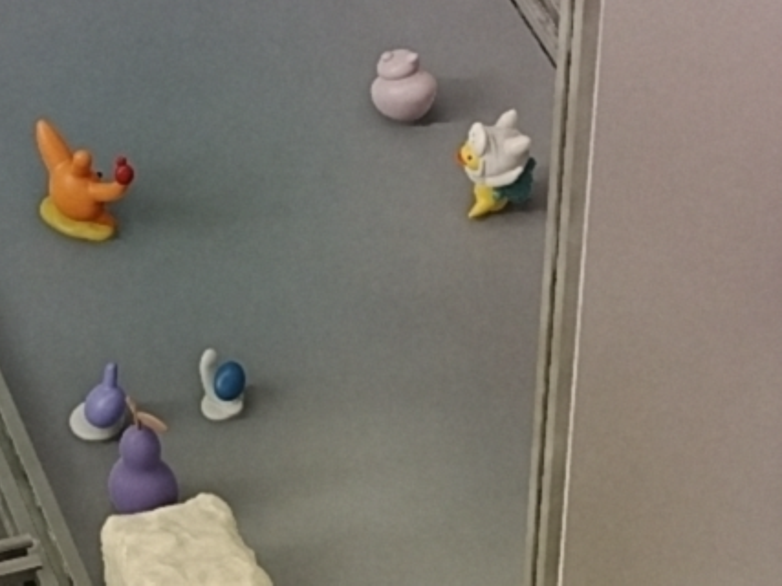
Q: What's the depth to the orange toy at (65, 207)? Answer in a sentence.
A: The orange toy at (65, 207) lies at roughly 8.8 feet from the camera.
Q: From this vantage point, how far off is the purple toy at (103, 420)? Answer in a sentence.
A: The distance from the camera to the purple toy at (103, 420) is 8.2 feet.
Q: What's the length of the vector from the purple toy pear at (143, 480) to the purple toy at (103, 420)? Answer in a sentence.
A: The straight-line distance between the purple toy pear at (143, 480) and the purple toy at (103, 420) is 0.3 feet.
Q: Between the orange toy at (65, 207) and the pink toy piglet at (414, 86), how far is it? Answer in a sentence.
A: The direct distance between the pink toy piglet at (414, 86) and the orange toy at (65, 207) works out to 0.9 feet.
